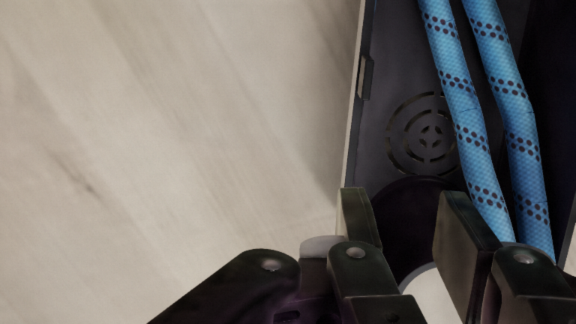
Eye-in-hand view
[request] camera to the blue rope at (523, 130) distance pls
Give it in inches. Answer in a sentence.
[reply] In this image, the depth of the blue rope at (523, 130) is roughly 9.6 inches.
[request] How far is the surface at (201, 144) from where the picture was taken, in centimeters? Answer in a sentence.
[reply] The range from the camera to the surface at (201, 144) is 28.5 centimeters.
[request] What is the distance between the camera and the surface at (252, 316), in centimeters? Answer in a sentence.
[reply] Looking through the camera, the surface at (252, 316) is about 10.7 centimeters away.
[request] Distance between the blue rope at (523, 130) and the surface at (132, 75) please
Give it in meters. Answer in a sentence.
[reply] The distance from the blue rope at (523, 130) to the surface at (132, 75) is 0.176 meters.
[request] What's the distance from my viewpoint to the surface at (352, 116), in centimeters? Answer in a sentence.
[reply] Relative to the camera, the surface at (352, 116) sits at a depth of 22.1 centimeters.
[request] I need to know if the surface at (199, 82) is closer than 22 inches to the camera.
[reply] yes
